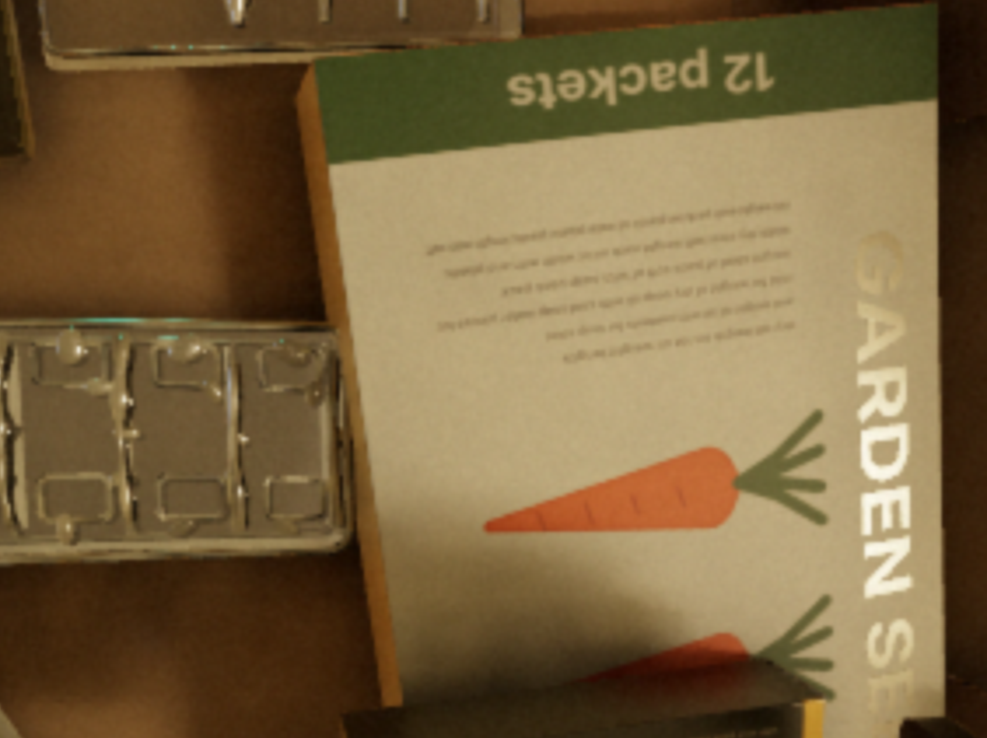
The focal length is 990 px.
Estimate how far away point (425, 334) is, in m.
0.17
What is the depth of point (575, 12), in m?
0.20
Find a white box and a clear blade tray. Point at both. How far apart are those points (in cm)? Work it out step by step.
White box: pixel (561, 417), depth ≈ 17.4 cm
Clear blade tray: pixel (36, 403), depth ≈ 17.0 cm
Gap in the image plane ≈ 9.1 cm
Depth gap = 17.4 - 17.0 = 0.4 cm
Distance = √(gap in the image plane² + depth gap²) = √(9.1² + 0.4²) = 9.1 cm
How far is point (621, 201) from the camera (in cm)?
16.9
